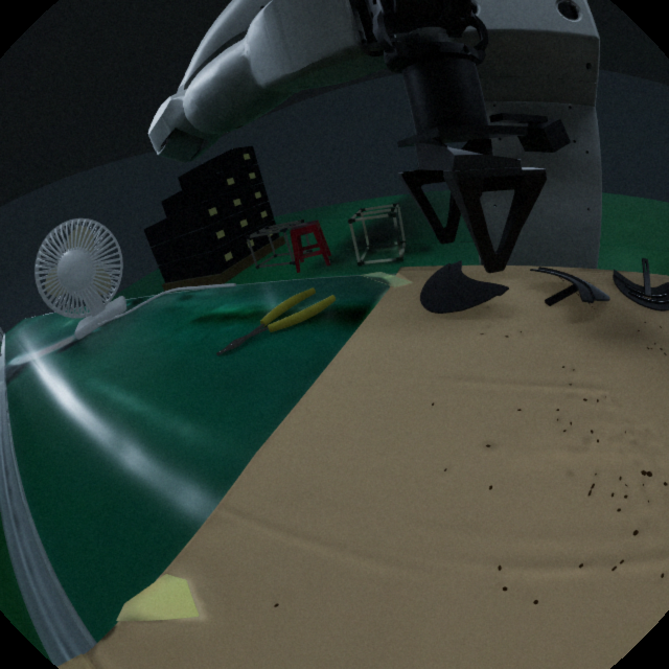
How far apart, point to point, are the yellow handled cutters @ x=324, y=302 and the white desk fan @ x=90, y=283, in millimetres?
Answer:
~533 millimetres.
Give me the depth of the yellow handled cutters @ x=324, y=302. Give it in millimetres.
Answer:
~286 millimetres.
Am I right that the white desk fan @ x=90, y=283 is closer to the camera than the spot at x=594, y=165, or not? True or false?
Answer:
False.
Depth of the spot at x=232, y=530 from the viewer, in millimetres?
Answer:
~112 millimetres.
